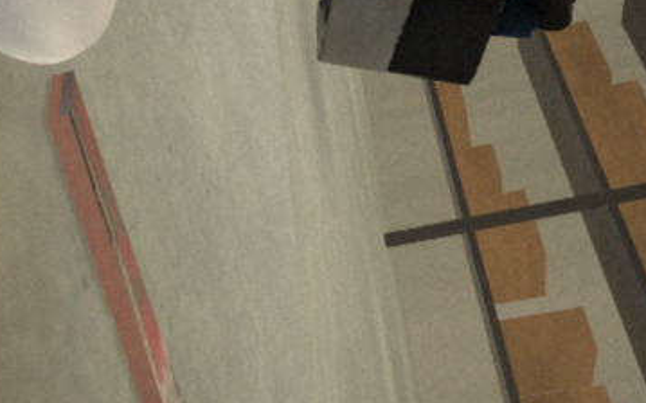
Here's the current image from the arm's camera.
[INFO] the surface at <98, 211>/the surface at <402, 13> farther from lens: the surface at <98, 211>
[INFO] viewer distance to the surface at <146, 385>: 39.5 cm
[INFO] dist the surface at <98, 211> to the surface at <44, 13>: 23.7 cm
